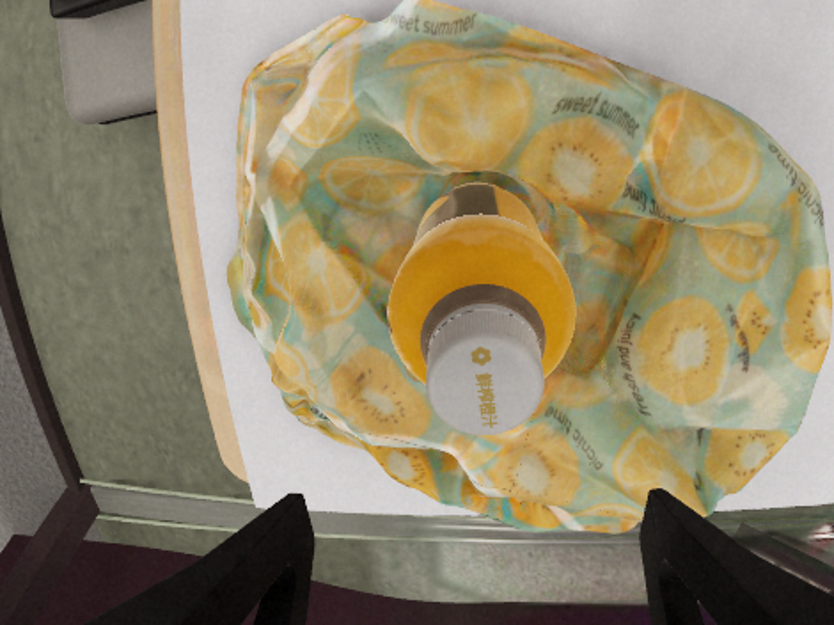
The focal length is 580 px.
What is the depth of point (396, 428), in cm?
26.2
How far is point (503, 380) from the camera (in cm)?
14.5
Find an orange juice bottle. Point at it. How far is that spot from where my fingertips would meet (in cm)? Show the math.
Where the fingertips would meet: at (476, 517), depth: about 11.5 cm
Orange juice bottle: at (449, 270), depth: about 16.1 cm
Ahead = object depth - fingertip depth = 16.1 - 11.5 = 4.6 cm
Right of the fingertips: about -0.8 cm
Down from the fingertips: about -5.9 cm
Total distance = sqrt(ahead^2 + right^2 + down^2) = sqrt(4.6^2 + (-0.8)^2 + (-5.9)^2) = 7.5 cm
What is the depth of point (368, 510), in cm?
38.0
